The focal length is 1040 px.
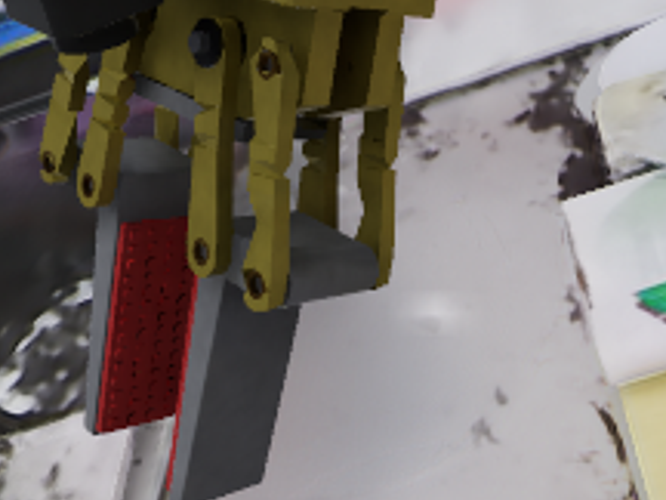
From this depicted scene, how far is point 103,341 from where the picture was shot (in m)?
0.280

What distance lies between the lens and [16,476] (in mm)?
745

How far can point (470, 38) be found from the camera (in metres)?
0.987

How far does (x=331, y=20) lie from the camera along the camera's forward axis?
0.208m

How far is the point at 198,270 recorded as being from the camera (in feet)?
0.775

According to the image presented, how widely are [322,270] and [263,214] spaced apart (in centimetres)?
1.7

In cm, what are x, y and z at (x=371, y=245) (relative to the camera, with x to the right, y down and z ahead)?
(0.9, -0.1, 23.7)

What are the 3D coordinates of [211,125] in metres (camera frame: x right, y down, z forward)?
(-0.025, -0.027, 0.228)

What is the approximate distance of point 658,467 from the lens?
1.617 ft

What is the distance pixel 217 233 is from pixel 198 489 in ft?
0.219

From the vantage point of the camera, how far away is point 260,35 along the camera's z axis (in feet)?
0.720

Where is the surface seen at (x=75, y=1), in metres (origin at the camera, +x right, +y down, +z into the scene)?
(-0.048, -0.048, 0.210)

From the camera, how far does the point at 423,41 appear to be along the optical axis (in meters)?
1.022

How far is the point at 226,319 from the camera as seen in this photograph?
0.243 metres
